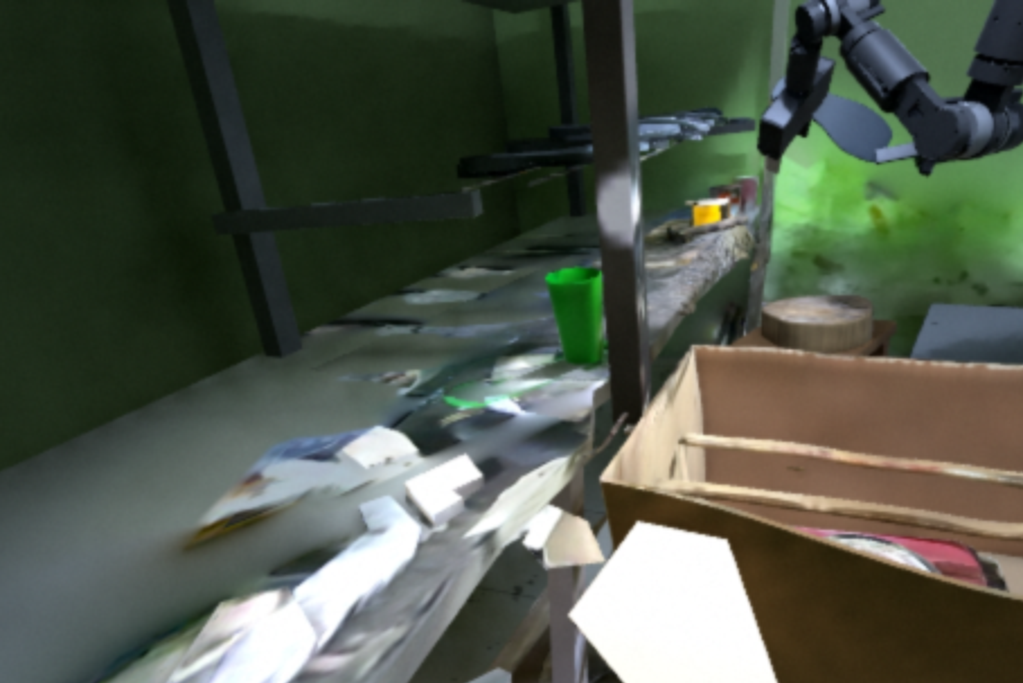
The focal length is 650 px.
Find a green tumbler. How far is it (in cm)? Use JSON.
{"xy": [580, 303], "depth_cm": 79.6}
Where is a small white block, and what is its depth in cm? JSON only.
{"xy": [454, 476], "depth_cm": 58.4}
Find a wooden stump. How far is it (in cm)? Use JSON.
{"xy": [803, 316], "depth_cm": 119.2}
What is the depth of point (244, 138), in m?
0.944
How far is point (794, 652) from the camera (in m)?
0.583
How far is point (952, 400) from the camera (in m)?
0.828
